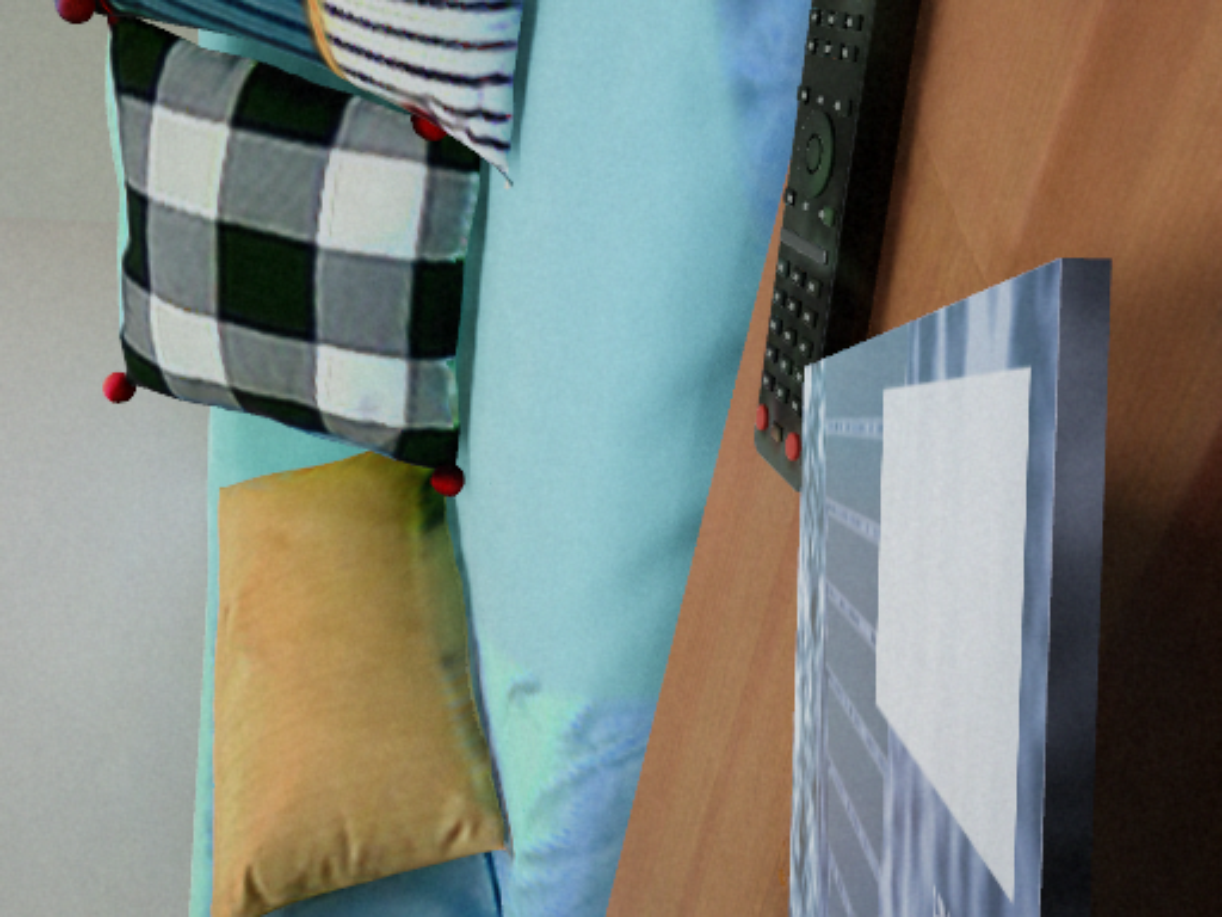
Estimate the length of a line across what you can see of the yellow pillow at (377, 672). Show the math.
True size ≈ 22.8 cm
Opposite edges: (215, 700), (469, 657)
Size in the image = sqrt((469 - 215)^2 + (700 - 657)^2) = 258 px
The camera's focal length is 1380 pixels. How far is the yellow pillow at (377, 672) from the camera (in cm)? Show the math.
Depth = focal length * true size / size in the image = 1380 * 22.8 / 258 = 122.0 cm
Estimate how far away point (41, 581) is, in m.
1.771
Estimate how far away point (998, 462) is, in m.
0.125
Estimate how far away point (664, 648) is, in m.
0.887
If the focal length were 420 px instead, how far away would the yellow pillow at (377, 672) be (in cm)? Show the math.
Depth = focal length * true size / size in the image = 420 * 22.8 / 258 = 37.1 cm
